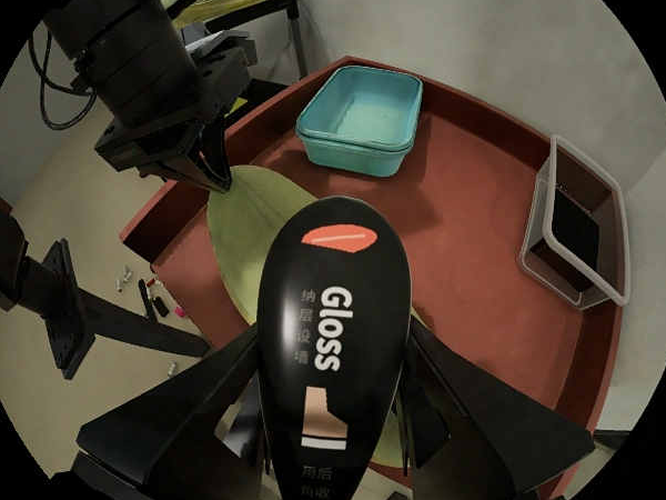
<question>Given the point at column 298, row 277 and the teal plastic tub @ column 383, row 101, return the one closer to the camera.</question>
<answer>point at column 298, row 277</answer>
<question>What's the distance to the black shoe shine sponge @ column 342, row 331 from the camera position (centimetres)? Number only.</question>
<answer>7.0</answer>
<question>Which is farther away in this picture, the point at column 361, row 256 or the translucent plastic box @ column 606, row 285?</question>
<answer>translucent plastic box @ column 606, row 285</answer>
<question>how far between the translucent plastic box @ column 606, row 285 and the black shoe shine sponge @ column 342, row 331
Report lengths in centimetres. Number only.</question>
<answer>22.3</answer>
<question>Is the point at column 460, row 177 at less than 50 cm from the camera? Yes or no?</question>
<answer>Yes.</answer>
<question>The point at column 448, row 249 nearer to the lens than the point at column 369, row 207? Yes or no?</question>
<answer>No.</answer>
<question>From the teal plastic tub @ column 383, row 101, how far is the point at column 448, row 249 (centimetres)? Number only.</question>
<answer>23.6</answer>
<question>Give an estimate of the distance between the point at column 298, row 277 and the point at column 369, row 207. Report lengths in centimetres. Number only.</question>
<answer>3.6</answer>
